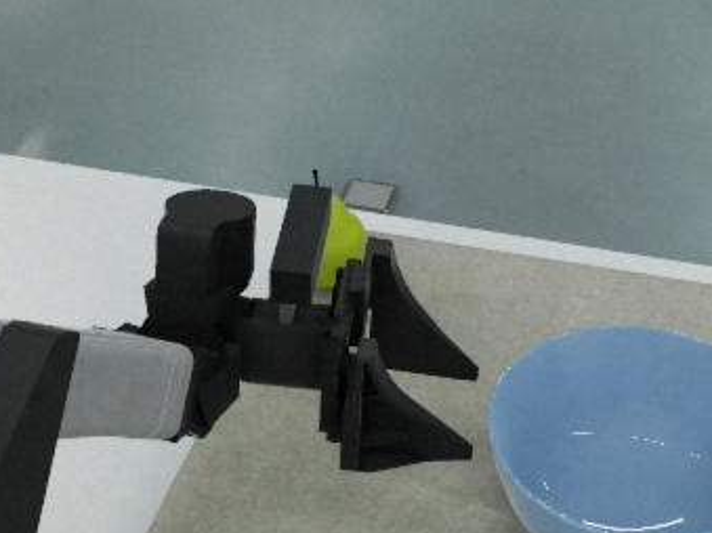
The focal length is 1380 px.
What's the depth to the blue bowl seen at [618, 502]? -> Roughly 94.2 cm.
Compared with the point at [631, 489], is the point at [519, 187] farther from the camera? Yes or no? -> Yes.
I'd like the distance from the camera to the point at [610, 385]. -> Roughly 98.2 cm.
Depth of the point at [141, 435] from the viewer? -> Roughly 78.7 cm.
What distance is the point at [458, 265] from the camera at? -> Roughly 116.0 cm.
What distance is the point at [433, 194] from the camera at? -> Roughly 264.4 cm.
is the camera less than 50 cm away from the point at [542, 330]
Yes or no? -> No.
